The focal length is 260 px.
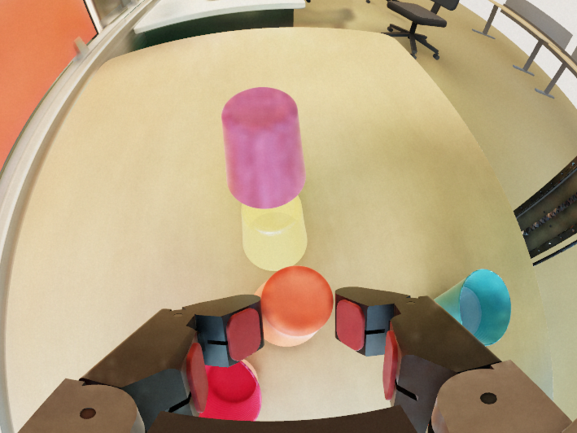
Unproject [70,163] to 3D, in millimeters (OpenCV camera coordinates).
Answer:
(-425, -105, 363)

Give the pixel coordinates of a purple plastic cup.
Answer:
[273,150]

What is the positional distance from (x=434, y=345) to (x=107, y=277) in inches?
13.93

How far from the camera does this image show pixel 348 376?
23.1cm

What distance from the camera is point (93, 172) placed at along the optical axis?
35.0 centimetres

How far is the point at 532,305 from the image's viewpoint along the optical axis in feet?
0.823

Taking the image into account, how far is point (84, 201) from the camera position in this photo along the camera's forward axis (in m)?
0.324

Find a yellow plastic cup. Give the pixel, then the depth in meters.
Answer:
[285,243], 0.235 meters

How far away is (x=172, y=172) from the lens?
13.64 inches

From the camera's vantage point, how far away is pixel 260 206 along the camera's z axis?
22.0 centimetres

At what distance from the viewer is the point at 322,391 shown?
0.224 meters

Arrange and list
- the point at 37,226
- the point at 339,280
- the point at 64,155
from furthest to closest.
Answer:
the point at 64,155 > the point at 37,226 > the point at 339,280

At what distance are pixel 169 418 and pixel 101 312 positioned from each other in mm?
326

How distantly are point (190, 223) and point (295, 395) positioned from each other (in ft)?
0.786

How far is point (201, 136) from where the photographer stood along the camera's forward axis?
37.8 cm

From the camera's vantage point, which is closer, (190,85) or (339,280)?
(339,280)

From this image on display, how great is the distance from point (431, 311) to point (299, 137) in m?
0.150

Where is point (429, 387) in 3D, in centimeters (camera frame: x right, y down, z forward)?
(5.5, 6.6, 7.3)

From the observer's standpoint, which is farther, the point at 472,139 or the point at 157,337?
the point at 472,139

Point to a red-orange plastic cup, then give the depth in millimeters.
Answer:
(295, 299), 181 millimeters
